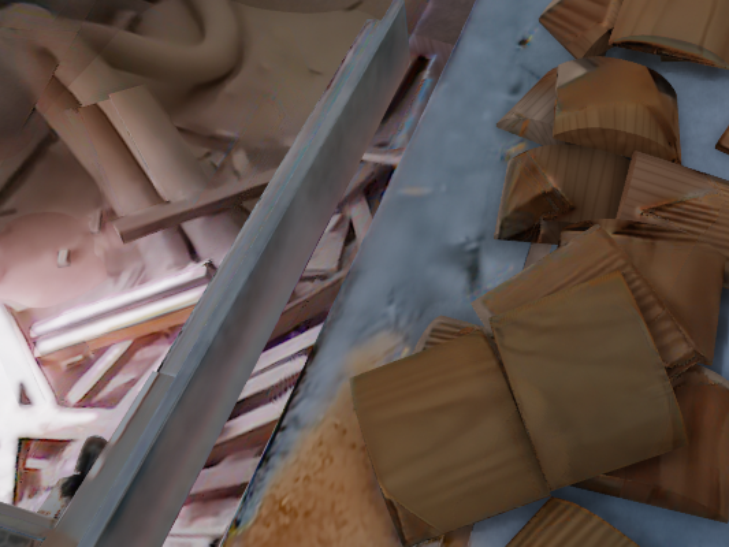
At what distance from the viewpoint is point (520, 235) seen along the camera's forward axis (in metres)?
0.711

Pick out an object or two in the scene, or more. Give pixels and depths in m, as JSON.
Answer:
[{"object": "heaped wooden block", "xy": [602, 118], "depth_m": 0.724}]

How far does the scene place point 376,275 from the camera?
0.714 m

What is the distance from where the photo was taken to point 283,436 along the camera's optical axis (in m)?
0.623

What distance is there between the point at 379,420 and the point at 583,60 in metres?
0.418

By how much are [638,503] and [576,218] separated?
0.800 feet

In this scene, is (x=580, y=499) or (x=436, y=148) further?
(x=436, y=148)

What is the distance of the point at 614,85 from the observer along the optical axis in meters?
0.750

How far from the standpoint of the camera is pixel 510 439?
0.545 m

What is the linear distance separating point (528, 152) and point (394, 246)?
156mm

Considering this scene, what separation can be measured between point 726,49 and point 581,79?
16.0cm

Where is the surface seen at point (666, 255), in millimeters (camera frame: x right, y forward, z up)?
(226, 608, 14)

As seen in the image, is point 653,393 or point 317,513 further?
point 317,513

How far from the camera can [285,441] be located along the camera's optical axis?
0.620 m

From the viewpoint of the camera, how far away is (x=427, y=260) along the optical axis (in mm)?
718

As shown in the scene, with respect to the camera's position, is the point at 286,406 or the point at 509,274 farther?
the point at 509,274

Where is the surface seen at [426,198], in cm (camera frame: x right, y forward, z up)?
(5.8, 76.7, 7.0)

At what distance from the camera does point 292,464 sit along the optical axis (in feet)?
1.991
